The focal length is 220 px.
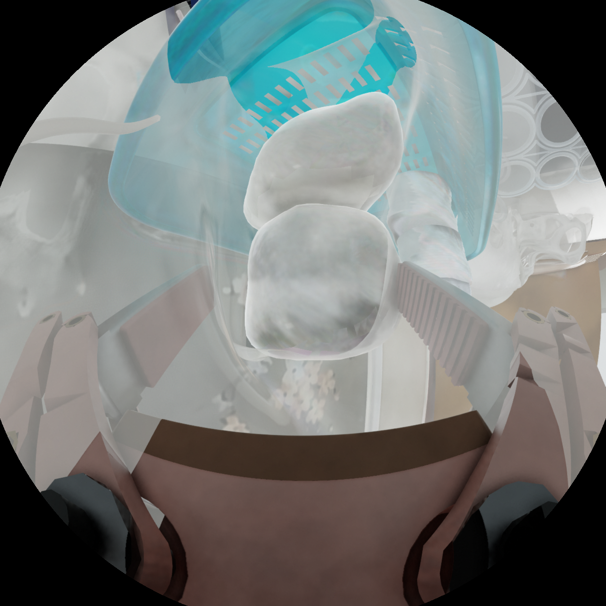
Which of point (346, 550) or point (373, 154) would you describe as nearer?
point (346, 550)

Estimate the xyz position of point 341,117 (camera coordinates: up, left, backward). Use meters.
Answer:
(0.088, -0.018, -0.079)

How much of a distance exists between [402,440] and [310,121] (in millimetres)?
119

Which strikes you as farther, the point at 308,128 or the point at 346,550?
the point at 308,128

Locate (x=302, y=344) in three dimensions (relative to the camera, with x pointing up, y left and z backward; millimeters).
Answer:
(-18, 0, -94)

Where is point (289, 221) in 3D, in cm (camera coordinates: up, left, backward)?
(3.8, 0.6, -9.8)

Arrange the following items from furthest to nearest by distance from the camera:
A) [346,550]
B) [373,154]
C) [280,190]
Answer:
[280,190] → [373,154] → [346,550]

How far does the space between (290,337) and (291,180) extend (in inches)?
2.79

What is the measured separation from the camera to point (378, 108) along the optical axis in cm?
7.5

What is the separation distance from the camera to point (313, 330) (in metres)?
0.09

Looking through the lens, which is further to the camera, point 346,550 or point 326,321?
point 326,321

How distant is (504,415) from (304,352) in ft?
0.28

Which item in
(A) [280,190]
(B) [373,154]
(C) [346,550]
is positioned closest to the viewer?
(C) [346,550]

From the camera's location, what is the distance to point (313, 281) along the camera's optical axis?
0.293 ft

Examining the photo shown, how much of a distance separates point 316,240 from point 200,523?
0.305ft

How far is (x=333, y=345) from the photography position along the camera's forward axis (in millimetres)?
92

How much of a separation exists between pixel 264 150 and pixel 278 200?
0.03 meters

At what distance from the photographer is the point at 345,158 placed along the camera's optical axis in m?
0.08

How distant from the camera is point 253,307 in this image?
4.06 inches

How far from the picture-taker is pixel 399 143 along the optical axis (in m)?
0.08

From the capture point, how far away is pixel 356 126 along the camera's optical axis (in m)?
0.08

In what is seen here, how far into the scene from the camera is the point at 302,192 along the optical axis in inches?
3.91
